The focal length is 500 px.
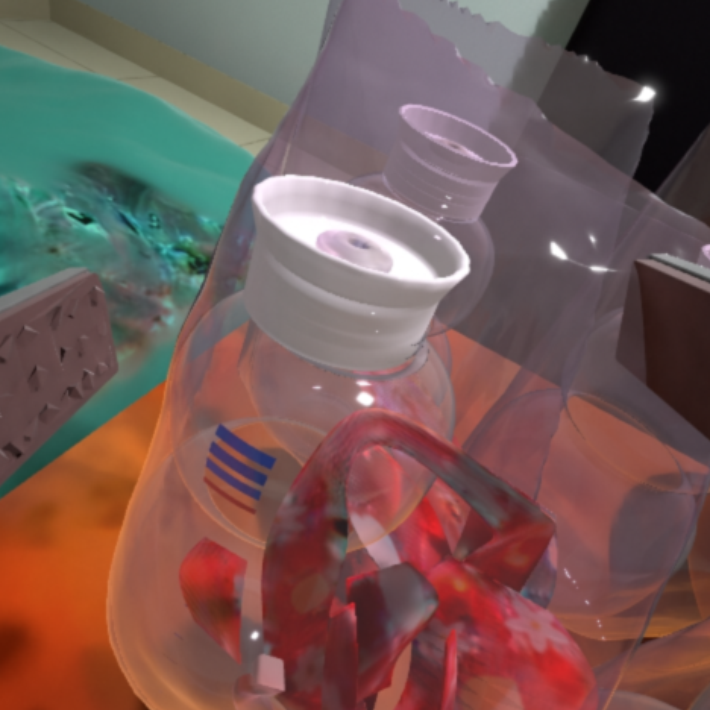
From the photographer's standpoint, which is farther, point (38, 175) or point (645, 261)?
point (38, 175)

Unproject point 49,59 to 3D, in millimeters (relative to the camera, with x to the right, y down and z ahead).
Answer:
(-801, -775, 1313)

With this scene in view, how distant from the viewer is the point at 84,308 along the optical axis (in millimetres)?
85

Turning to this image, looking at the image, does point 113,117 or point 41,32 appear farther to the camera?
point 41,32

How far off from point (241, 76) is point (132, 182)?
108.8 centimetres

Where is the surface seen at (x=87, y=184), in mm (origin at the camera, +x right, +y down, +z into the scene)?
(-238, -152, 447)

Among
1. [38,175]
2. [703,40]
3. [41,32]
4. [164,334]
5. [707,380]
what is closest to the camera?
[707,380]

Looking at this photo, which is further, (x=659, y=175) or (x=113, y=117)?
(x=659, y=175)

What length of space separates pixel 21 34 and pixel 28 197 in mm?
1408

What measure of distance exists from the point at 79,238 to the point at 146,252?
0.162 ft

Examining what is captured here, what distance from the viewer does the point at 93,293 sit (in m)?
0.087

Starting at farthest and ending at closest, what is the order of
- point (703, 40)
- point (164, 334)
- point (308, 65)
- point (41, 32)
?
point (41, 32), point (308, 65), point (703, 40), point (164, 334)

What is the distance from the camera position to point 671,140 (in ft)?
2.819

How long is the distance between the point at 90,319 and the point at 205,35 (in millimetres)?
1588

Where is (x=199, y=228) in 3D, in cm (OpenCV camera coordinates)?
(-14.9, -12.2, 48.2)

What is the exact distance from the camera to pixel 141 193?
0.474m

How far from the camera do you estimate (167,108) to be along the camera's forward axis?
63.2 centimetres

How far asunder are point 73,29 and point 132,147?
141.9 cm

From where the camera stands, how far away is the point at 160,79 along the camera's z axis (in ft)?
4.795

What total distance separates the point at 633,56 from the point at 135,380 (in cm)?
92.8

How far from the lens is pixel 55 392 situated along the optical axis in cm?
7.7

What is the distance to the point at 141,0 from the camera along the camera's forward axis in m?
1.396

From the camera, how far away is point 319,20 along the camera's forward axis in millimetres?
1219
